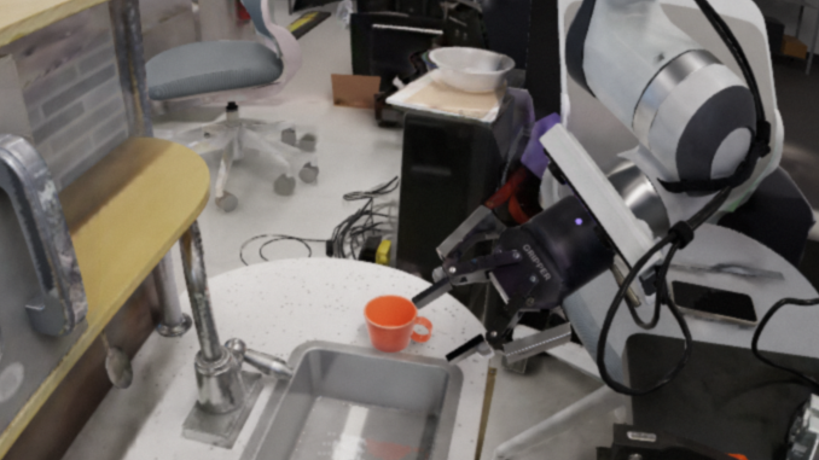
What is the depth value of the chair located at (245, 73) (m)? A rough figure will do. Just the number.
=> 1.95
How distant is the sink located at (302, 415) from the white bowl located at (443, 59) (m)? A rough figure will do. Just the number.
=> 1.17
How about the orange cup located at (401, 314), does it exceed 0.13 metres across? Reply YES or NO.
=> NO
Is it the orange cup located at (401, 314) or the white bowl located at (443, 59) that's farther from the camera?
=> white bowl
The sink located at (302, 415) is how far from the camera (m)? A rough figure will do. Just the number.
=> 0.69
